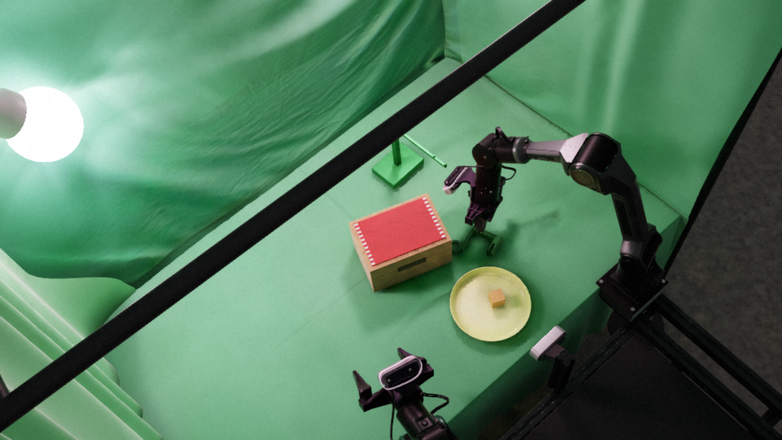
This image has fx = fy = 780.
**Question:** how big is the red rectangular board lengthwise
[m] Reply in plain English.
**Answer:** At full length, the red rectangular board measures close to 0.18 meters.

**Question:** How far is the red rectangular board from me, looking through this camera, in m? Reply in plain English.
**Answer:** The depth of the red rectangular board is 1.79 meters.

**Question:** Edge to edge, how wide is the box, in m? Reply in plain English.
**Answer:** The real-world width of the box is close to 0.21 meters.

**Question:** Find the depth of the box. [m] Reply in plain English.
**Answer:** The box has a depth from the camera of 1.77 meters.

